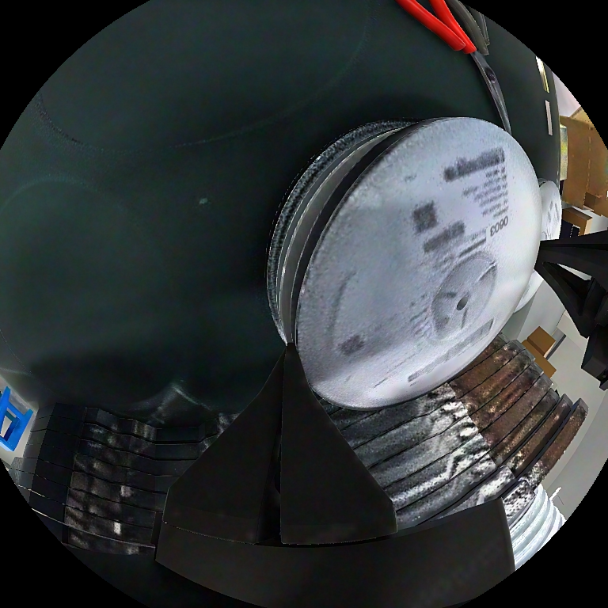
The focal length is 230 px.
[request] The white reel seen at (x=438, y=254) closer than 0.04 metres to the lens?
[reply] no
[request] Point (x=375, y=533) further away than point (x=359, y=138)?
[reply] no
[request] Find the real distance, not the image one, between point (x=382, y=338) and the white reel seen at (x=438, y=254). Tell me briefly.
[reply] From point (x=382, y=338) to the white reel seen at (x=438, y=254) it is 0.043 metres.
